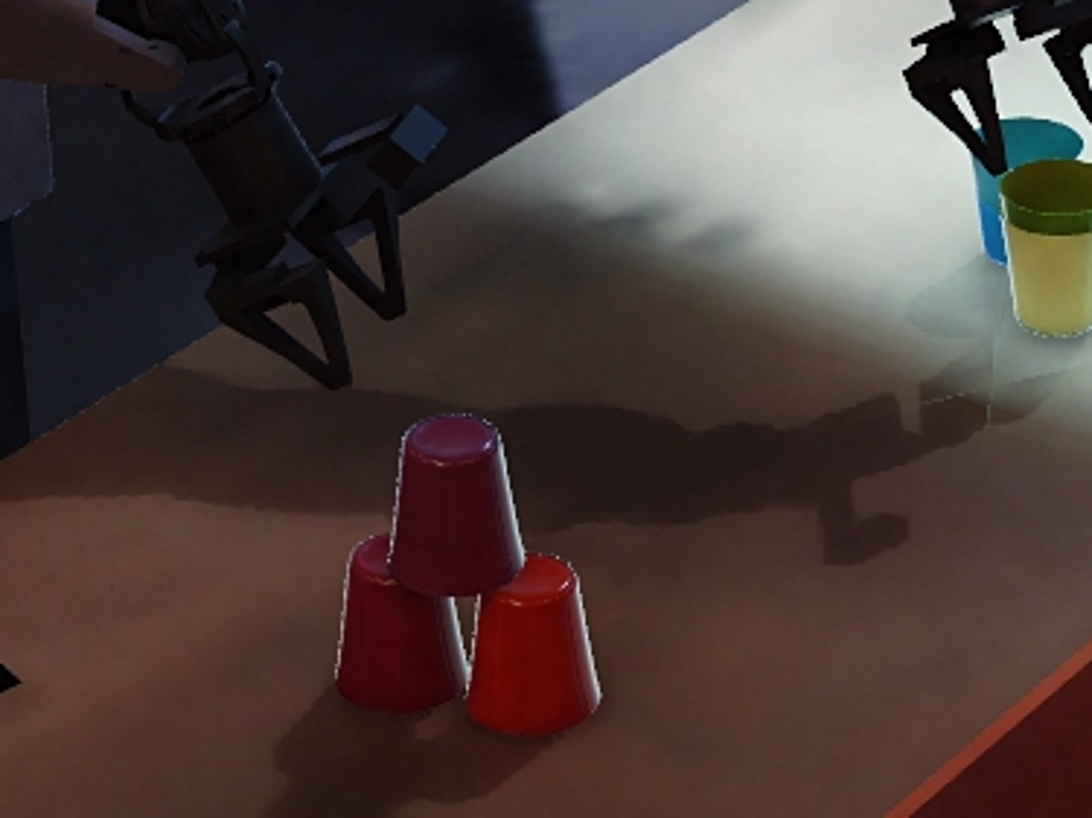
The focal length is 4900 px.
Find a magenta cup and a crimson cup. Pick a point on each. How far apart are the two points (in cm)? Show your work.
Magenta cup: pixel (449, 470), depth ≈ 269.9 cm
Crimson cup: pixel (385, 662), depth ≈ 275.9 cm
Offset in the image plane ≈ 12.0 cm
Depth offset = 275.9 - 269.9 = 6.0 cm
Distance = sqrt(offset in the image plane^2 + depth offset^2) = sqrt(12.0^2 + 6.0^2) = 13.4 cm
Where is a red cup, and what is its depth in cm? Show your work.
Pixel: (540, 633)
Edges: (532, 553), (532, 735)
Size in pixels = 735 - 553 = 182 px
Actual size ≈ 10.1 cm
Distance from the camera = focal length * actual size / size in pixels = 4900 * 10.1 / 182 = 271.9 cm
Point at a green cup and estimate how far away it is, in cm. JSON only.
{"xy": [1046, 199], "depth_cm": 317.2}
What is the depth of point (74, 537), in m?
2.946
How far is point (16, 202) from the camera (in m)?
3.250
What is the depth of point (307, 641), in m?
2.838
